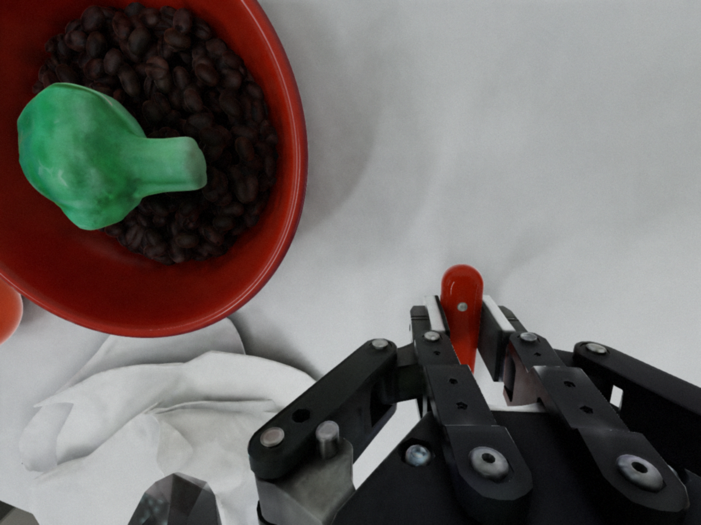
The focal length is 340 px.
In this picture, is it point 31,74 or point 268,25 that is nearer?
point 268,25

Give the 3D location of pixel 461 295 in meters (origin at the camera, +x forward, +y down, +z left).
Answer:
(0.142, 0.013, -0.046)

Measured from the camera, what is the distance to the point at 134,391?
220 mm

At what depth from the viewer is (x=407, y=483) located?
0.07m

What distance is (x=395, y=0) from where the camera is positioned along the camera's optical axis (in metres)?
0.16

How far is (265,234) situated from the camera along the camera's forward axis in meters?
0.17

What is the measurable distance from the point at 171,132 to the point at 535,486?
0.584 ft

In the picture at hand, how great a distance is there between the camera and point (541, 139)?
0.17 metres

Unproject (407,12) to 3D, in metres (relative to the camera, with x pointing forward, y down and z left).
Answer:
(0.160, -0.117, -0.027)

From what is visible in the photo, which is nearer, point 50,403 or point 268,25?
point 268,25

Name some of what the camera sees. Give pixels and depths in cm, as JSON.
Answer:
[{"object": "green toy broccoli", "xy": [112, 156], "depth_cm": 12.6}, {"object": "coffee bean", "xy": [128, 77], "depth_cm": 15.2}]

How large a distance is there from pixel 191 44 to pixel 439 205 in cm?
14.0

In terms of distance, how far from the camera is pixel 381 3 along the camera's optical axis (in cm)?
16.0

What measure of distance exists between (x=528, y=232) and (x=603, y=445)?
137 mm

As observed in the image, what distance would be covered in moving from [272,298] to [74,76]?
0.14 m

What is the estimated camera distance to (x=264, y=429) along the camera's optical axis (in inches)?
3.26

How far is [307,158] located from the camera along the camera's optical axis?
0.13 metres

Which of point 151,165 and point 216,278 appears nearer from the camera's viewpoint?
point 151,165
